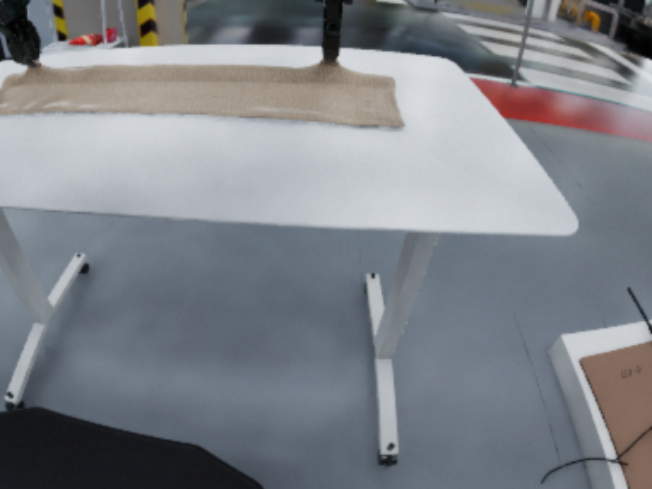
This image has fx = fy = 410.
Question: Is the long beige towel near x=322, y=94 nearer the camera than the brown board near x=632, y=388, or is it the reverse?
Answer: The long beige towel

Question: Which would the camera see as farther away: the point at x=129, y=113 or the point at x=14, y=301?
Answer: The point at x=14, y=301

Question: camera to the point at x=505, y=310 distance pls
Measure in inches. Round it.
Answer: 53 inches

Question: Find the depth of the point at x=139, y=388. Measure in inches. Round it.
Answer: 40 inches

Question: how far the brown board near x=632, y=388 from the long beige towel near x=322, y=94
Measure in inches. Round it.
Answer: 48 inches

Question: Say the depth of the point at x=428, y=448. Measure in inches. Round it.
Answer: 38 inches

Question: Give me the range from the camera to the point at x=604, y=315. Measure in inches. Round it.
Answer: 52 inches

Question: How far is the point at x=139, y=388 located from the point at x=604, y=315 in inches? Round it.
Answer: 63 inches

